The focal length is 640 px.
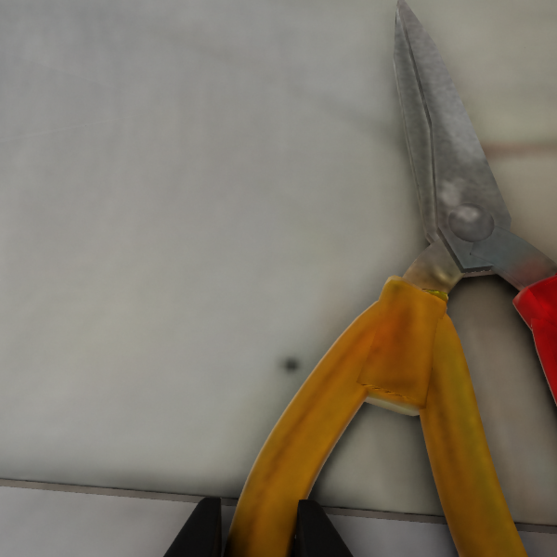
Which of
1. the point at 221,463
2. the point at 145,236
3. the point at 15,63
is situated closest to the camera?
the point at 221,463

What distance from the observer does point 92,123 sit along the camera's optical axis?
151 mm

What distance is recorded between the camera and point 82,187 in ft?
0.469

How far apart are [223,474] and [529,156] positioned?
10.1 centimetres

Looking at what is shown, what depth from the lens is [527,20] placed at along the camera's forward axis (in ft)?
0.569

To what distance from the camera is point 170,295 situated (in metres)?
0.132

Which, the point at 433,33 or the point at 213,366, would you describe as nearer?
the point at 213,366

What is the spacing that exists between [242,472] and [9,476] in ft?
0.138

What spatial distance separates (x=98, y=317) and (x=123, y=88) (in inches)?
2.43

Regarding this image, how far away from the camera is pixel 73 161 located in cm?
14.6

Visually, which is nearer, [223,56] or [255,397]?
[255,397]

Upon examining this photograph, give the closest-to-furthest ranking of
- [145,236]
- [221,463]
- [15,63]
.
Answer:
[221,463]
[145,236]
[15,63]

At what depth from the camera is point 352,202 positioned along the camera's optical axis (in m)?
0.144

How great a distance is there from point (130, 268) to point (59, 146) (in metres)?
0.038

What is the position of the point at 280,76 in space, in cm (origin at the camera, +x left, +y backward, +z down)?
(-0.1, -16.1, -5.0)

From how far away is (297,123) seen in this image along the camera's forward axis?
6.07 inches

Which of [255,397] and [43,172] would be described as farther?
[43,172]

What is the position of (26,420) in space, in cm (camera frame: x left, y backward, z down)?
(4.7, -11.8, 2.7)

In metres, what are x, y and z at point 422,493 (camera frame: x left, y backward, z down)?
(-0.026, -0.116, 0.039)

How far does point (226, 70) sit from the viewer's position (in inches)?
6.34

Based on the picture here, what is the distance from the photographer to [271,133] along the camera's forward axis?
0.152m

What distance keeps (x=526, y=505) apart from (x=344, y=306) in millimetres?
49

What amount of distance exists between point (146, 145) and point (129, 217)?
20 mm
